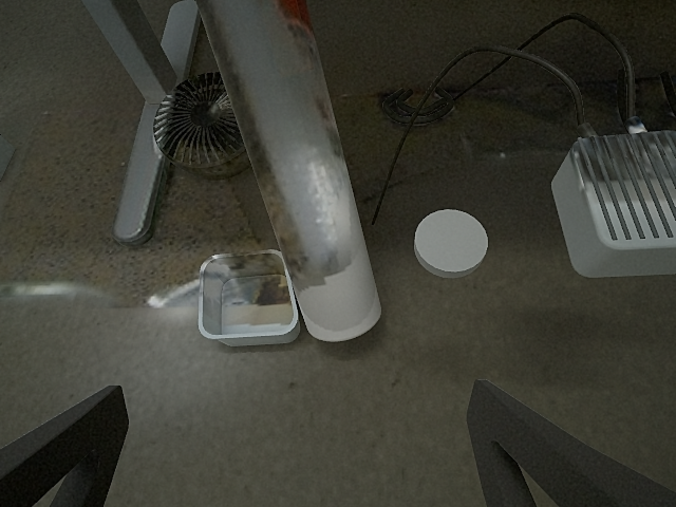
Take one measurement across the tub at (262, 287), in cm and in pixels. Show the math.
Real size ~ 14.0 cm
Edges: (242, 252), (251, 345)
Size in the image = sqrt((251 - 242)**2 + (345 - 252)**2) = 93 px
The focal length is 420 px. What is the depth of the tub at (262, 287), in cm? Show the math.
Distance = focal length * real size / size in the image = 420 * 14.0 / 93 = 63.2 cm
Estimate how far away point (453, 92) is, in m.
0.84
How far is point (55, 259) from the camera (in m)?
0.76
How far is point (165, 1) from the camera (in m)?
1.08
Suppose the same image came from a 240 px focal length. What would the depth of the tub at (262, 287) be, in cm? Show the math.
Distance = focal length * real size / size in the image = 240 * 14.0 / 93 = 36.1 cm
